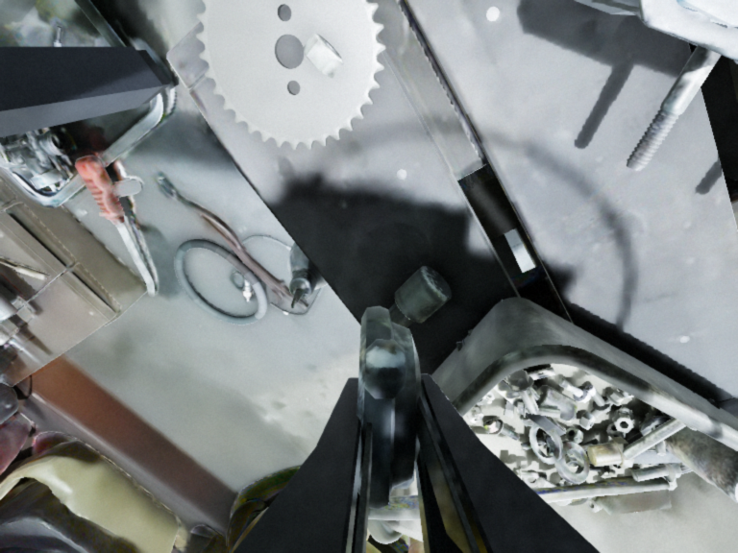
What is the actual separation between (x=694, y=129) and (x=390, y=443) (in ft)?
0.526

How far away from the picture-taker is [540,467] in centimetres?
24.8

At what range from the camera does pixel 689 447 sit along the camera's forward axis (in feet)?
0.600

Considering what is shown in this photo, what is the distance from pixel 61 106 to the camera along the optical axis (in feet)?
0.996

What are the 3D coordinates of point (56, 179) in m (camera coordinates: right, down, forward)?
(-0.404, -0.126, 0.508)

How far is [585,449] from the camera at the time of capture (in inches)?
8.90

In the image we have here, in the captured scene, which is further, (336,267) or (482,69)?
(336,267)

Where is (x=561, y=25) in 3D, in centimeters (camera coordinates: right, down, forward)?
(6.6, -8.6, 13.5)

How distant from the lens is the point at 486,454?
0.073m

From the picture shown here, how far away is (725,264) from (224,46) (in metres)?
0.225

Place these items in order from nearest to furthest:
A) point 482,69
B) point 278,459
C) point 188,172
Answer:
point 482,69, point 188,172, point 278,459

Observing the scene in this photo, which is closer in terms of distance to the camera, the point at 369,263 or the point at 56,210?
the point at 369,263

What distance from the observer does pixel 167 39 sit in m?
0.446

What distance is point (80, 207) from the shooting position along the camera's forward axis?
0.570m

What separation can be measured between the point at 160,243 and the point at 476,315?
0.536 metres

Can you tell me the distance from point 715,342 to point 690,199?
0.081 m

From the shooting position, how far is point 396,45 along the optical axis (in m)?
0.158
